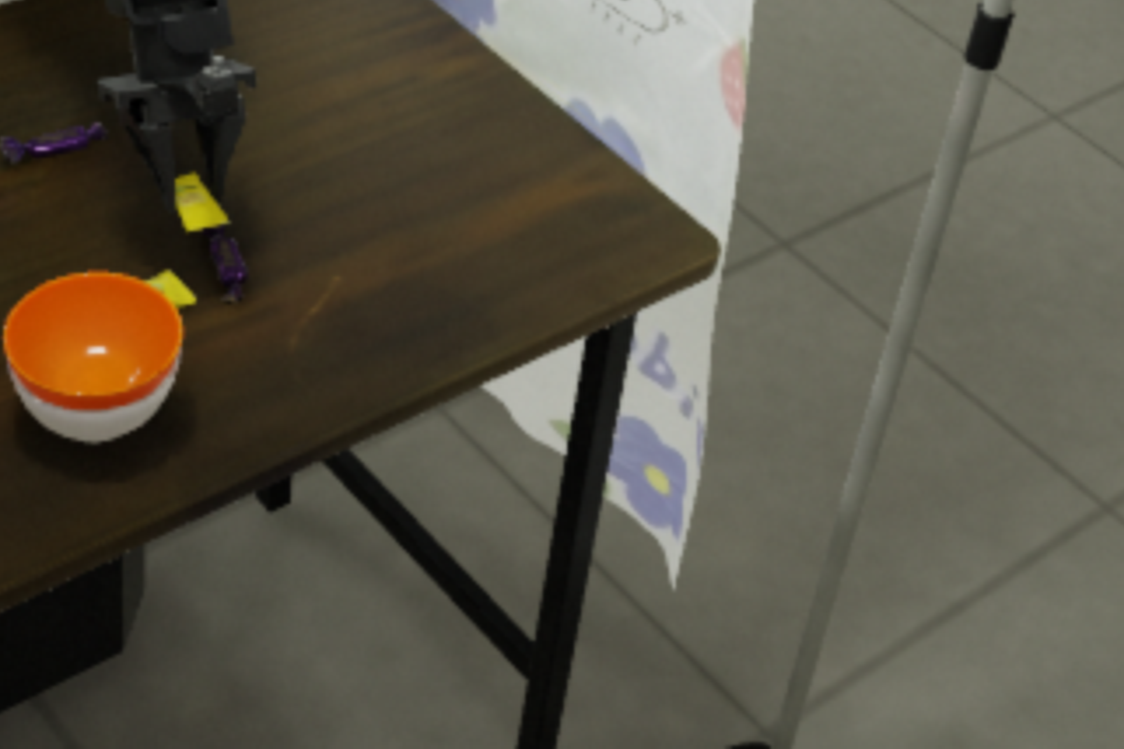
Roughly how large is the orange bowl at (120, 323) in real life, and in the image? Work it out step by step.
Real size ≈ 11.7 cm
Edge pixels: (4, 341), (181, 341)
Apparent size = 181 - 4 = 177 px
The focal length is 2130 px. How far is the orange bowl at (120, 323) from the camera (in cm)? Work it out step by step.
Depth = focal length · real size / apparent size = 2130 · 11.7 / 177 = 140.8 cm
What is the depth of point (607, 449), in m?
1.911
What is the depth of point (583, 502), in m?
1.933
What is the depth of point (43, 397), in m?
1.428
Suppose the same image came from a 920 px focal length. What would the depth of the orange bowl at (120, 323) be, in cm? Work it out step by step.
Depth = focal length · real size / apparent size = 920 · 11.7 / 177 = 60.8 cm
